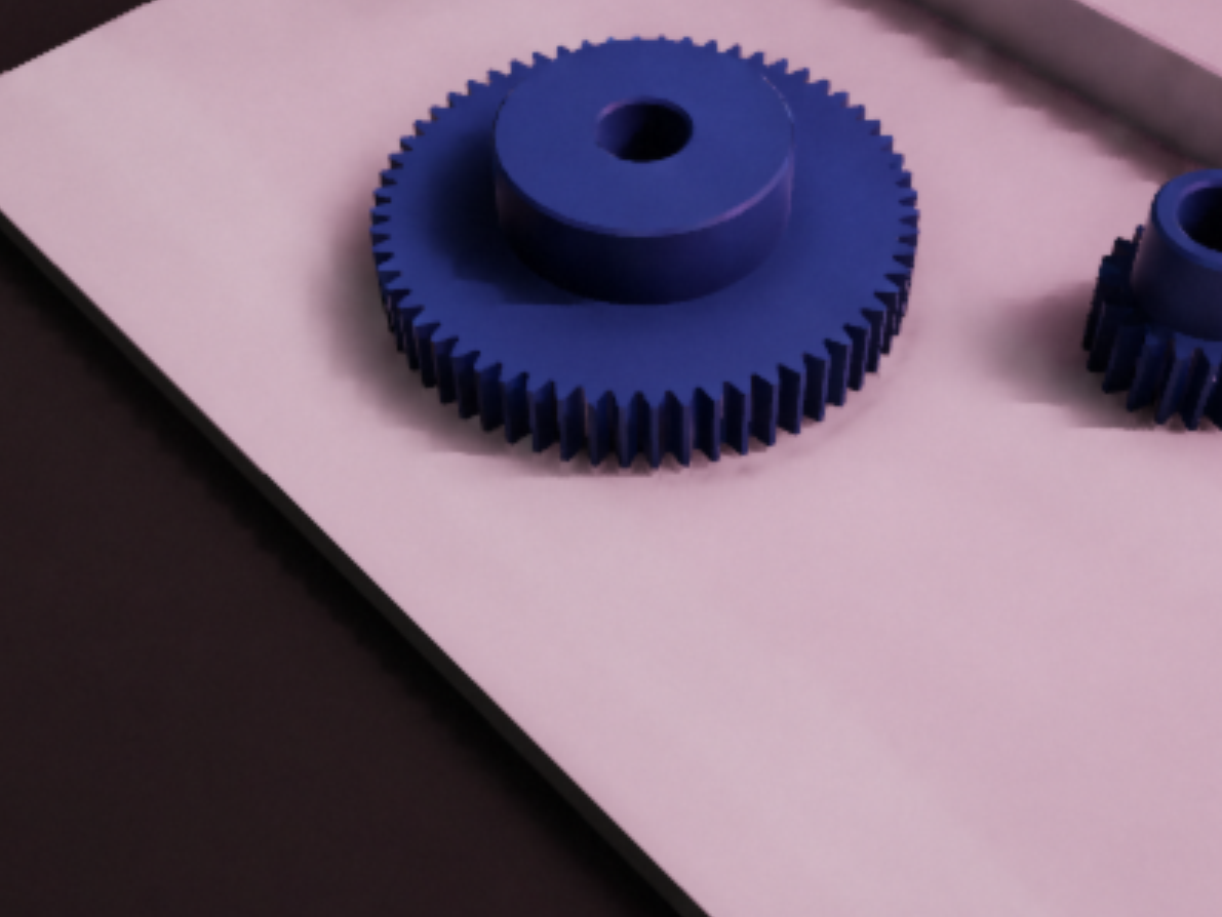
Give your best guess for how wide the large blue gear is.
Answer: 60 mm
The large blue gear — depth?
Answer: 174 mm
